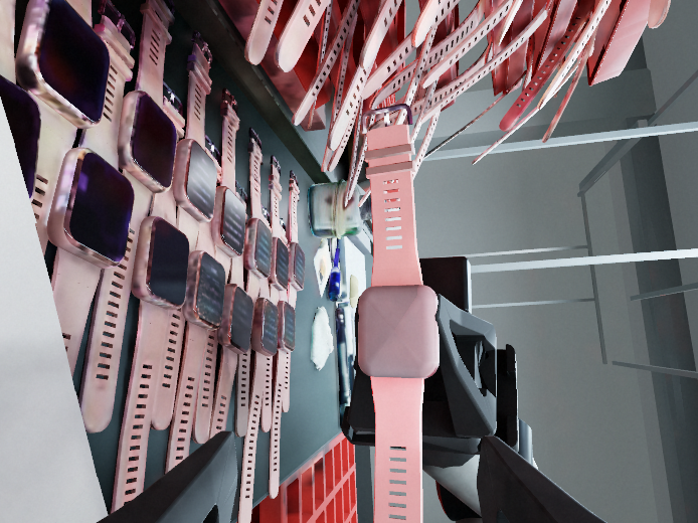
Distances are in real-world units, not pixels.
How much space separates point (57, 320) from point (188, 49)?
0.21m

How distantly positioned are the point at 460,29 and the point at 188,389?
282 millimetres

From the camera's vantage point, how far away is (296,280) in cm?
47.8

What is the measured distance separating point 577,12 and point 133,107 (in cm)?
32.2

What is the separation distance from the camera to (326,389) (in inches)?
24.35

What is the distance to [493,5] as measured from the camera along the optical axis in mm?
316

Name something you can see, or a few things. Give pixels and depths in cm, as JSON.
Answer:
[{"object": "pink watch", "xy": [398, 321], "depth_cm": 22.6}, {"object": "dark marker", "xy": [344, 353], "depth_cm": 68.6}]

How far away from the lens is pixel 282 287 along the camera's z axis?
43.5 cm

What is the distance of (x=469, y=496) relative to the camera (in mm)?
328

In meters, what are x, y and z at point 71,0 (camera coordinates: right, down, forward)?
(-0.116, -0.109, 0.204)

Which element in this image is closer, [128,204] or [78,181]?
[78,181]

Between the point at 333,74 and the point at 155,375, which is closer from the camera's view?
the point at 155,375

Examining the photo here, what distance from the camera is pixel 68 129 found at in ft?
0.64

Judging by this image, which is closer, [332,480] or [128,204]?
[128,204]

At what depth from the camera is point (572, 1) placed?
329 millimetres

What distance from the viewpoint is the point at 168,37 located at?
0.28 metres

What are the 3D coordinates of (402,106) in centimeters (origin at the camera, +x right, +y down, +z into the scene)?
(2.6, -7.5, 23.7)

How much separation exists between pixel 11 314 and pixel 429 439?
210 mm
